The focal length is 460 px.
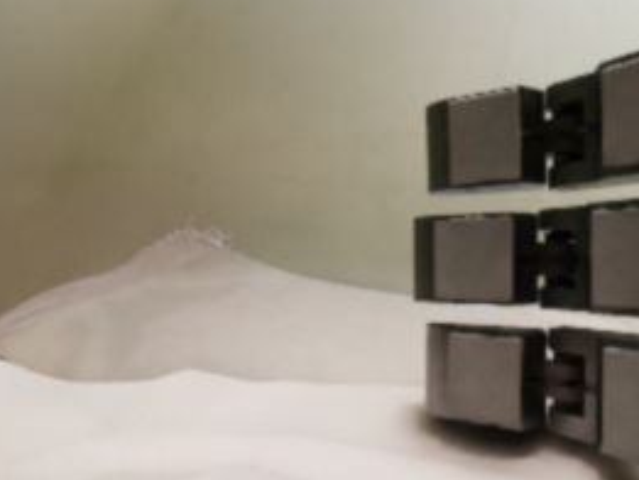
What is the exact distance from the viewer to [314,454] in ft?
0.426

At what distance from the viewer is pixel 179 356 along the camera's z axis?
0.708 feet

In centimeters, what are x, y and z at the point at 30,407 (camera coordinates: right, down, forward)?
(-11.6, 6.7, 17.1)

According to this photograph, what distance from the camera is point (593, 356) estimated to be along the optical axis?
13.7cm

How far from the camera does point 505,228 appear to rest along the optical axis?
145mm

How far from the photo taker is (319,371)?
0.673 ft

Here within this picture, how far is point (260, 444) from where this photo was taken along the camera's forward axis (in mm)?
138

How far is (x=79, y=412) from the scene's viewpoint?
0.574 ft

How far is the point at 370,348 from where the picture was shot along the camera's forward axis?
0.217m

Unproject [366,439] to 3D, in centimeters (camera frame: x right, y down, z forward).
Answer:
(1.3, 6.6, 15.0)

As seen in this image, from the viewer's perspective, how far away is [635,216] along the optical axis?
0.125 meters

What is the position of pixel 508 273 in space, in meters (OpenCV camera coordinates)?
(0.055, 0.011, 0.144)

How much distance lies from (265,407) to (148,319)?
3.72 inches
